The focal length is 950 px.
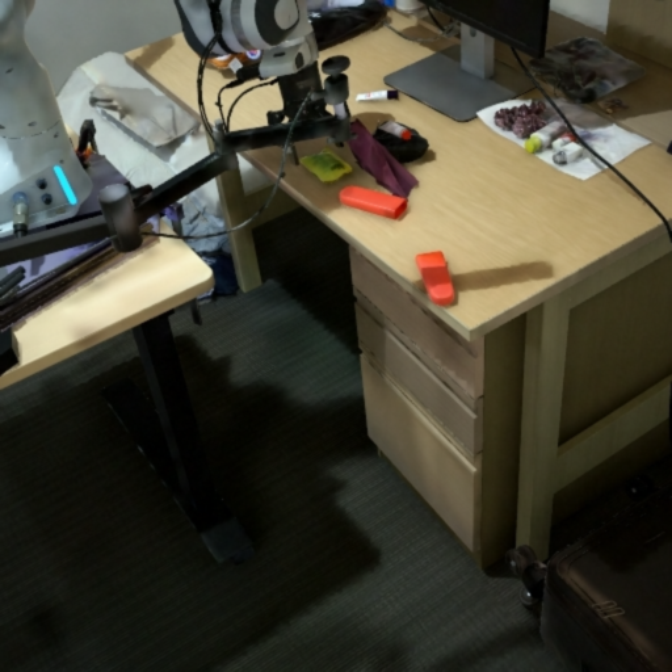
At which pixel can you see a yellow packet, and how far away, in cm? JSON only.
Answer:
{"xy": [330, 163], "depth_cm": 169.6}

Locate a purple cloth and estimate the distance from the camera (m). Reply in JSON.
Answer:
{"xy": [399, 185], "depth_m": 1.617}

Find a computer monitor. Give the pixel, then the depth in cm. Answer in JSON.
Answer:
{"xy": [474, 66], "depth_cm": 189.7}

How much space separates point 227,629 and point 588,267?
40.36 inches

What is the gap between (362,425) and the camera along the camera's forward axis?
7.474 feet

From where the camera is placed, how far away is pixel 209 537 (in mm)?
1986

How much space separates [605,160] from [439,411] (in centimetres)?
52.6

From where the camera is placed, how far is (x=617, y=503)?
6.696ft

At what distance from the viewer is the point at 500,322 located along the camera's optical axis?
4.581ft

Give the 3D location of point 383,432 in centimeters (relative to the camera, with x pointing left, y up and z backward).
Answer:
(-10.3, -20.7, -204.5)

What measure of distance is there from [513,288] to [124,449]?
1.22 meters

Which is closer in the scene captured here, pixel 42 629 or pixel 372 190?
pixel 372 190

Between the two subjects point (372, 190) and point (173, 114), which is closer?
point (372, 190)

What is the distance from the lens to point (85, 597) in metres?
2.00

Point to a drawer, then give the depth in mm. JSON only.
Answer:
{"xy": [435, 471], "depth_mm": 1884}

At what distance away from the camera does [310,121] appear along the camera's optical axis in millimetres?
1265

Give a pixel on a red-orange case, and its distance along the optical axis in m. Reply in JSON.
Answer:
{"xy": [368, 204], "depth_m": 1.591}

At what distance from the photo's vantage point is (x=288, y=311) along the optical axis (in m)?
2.62

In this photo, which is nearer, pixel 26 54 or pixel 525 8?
pixel 26 54

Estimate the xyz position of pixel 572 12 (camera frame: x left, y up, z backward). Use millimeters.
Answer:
(-511, 698, -2056)

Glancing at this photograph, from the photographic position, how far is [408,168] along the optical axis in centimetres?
169.3

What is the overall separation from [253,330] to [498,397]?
42.36 inches
